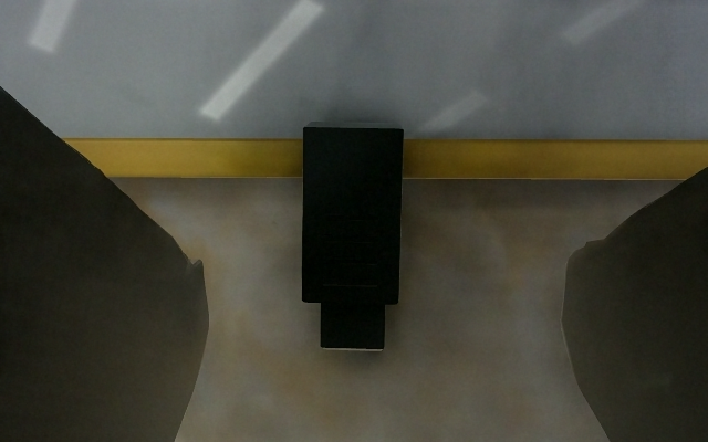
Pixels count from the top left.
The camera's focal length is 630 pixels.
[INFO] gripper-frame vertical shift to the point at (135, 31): 2cm up
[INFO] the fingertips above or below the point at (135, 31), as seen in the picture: Below
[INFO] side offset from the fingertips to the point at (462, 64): 1cm right
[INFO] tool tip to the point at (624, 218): 6cm
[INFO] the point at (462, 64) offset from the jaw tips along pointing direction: 2cm
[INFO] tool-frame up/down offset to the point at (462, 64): 2cm up
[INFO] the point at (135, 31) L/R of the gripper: Left
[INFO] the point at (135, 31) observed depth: 9cm
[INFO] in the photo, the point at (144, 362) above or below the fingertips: Below
